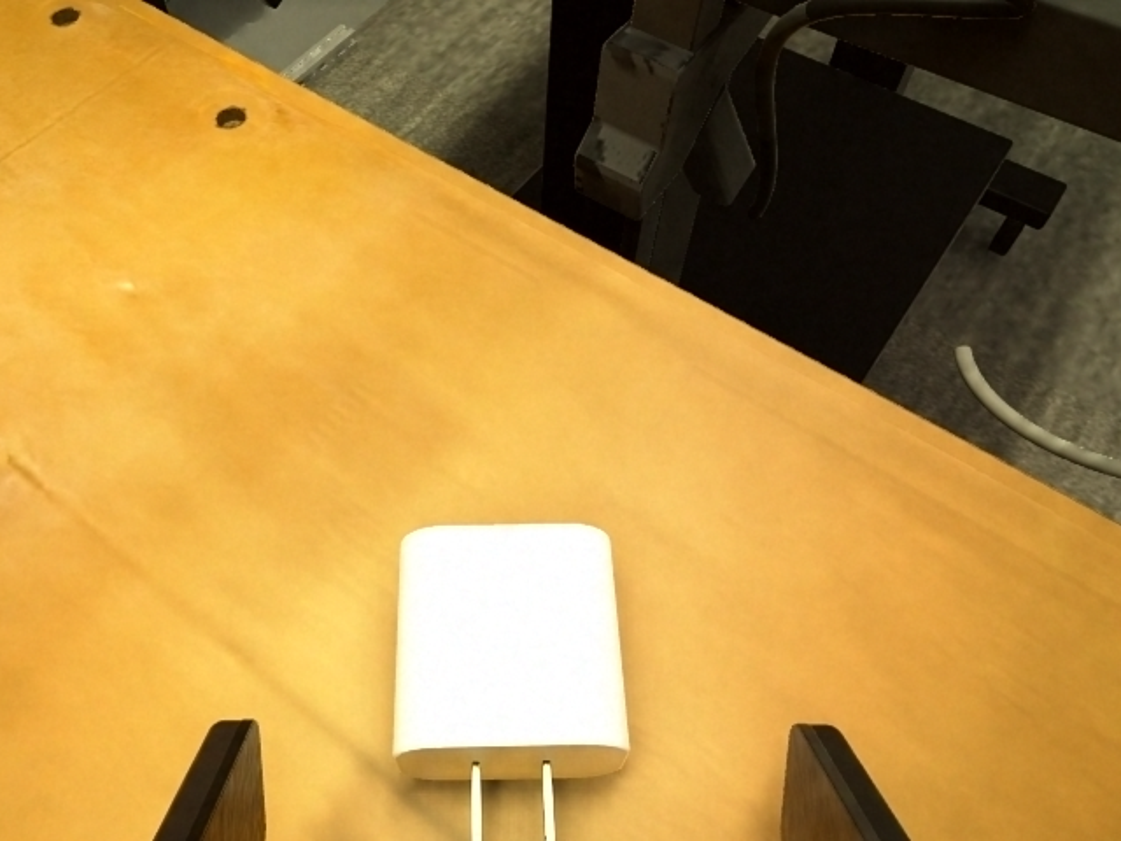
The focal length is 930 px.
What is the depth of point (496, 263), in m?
0.255
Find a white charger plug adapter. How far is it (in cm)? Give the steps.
Location: (501, 612)
Opposite edges: (510, 525), (510, 779)
Span in the image = 779 − 525 = 254 px
True span ≈ 4.8 cm
Depth = focal length × true span ÷ span in the image = 930 × 4.8 ÷ 254 = 17.6 cm
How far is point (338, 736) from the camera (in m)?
0.188
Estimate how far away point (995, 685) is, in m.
0.192
